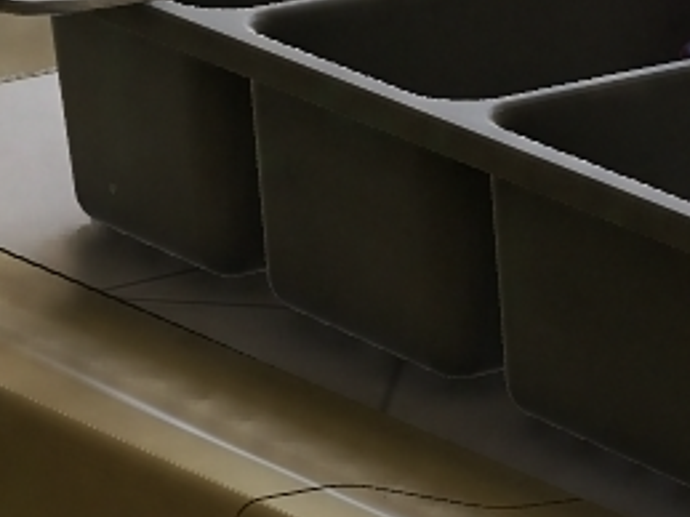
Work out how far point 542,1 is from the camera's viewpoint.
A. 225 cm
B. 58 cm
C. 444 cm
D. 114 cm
D. 114 cm
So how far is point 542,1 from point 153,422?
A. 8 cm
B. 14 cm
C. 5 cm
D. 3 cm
B. 14 cm
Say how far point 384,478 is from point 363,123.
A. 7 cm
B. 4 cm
A. 7 cm
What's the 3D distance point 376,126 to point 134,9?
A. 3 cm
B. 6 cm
B. 6 cm
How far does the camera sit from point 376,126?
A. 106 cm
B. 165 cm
A. 106 cm
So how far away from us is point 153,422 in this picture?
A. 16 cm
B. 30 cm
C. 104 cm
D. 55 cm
C. 104 cm
